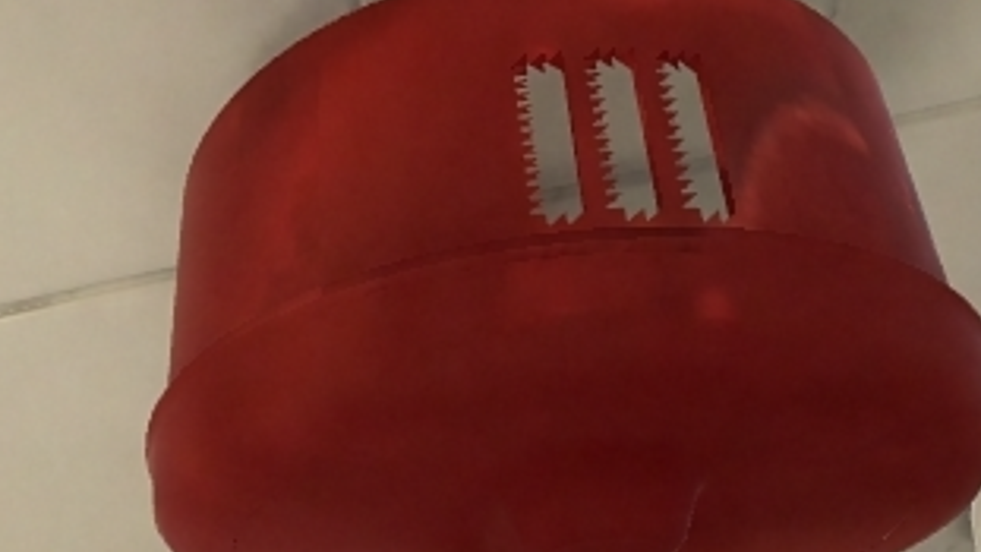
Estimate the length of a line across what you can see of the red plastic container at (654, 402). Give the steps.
True size: about 10.1 cm
Edges: (152, 411), (920, 206)
Apparent size = sqrt((920 - 152)^2 + (411 - 206)^2) = 795 px
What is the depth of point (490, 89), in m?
0.127
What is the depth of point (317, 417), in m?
0.122
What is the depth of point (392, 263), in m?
0.118
